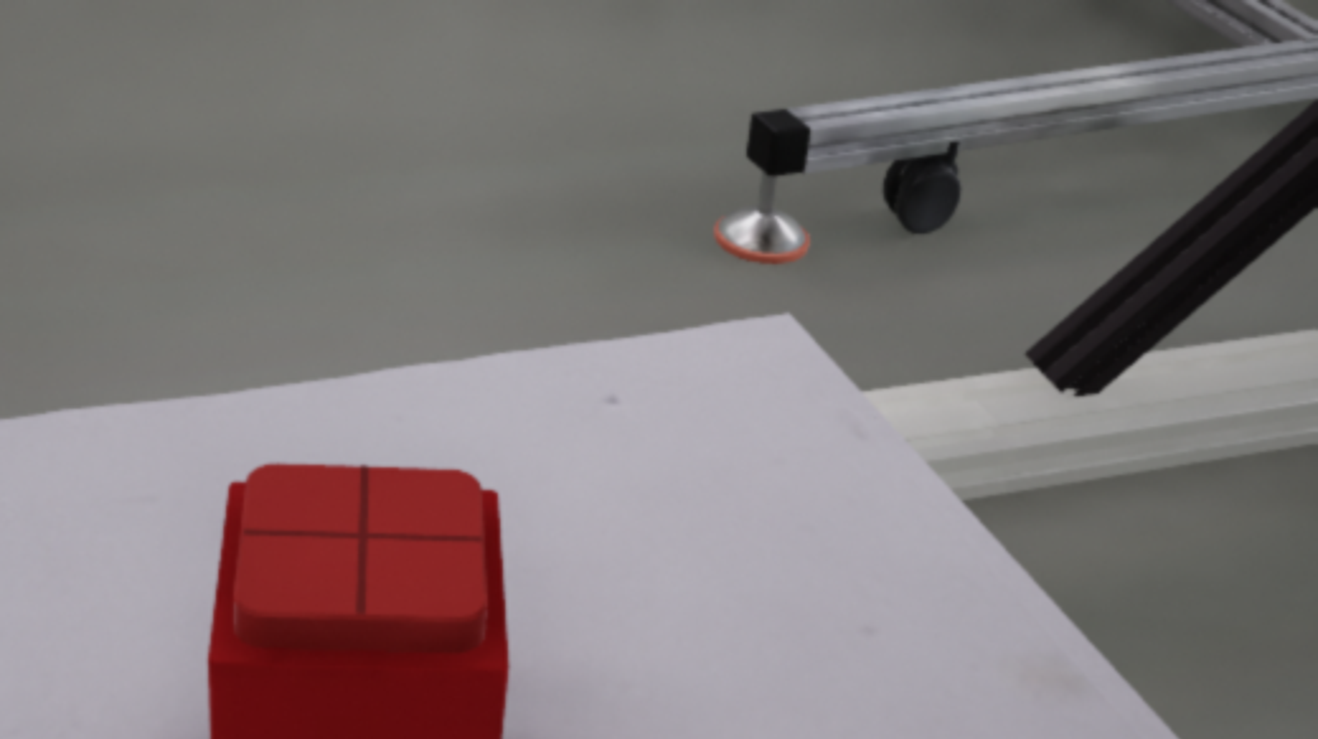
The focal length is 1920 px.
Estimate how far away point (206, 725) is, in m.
0.245
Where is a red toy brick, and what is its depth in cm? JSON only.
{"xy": [326, 686], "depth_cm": 20.0}
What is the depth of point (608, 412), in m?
0.307
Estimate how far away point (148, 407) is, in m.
0.299
